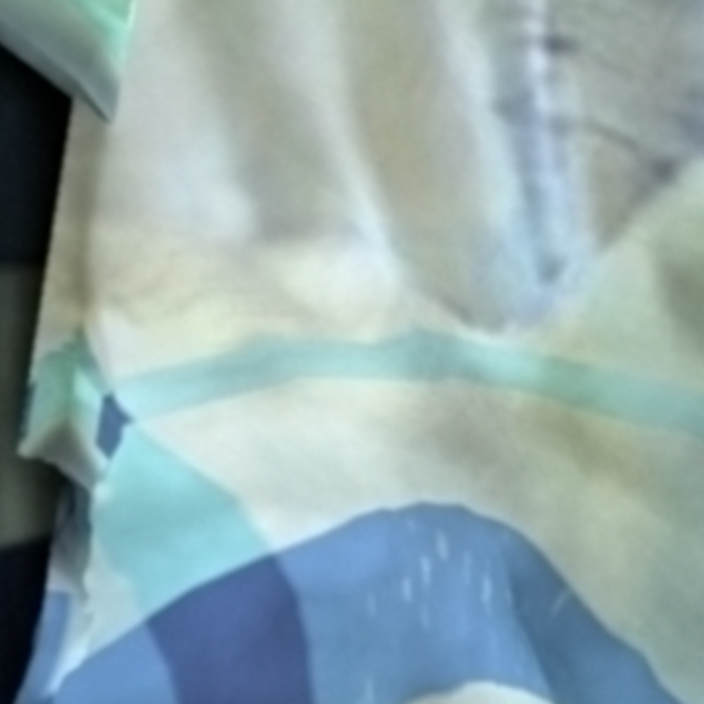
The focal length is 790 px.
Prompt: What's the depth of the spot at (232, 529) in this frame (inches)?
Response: The depth is 3.6 inches.

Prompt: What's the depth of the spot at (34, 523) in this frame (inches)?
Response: The depth is 3.5 inches.

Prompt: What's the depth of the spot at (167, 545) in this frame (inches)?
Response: The depth is 3.4 inches.

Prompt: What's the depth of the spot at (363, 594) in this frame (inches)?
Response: The depth is 4.2 inches.

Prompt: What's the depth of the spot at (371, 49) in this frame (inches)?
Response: The depth is 3.9 inches.

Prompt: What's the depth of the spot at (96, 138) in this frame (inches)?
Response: The depth is 3.2 inches.

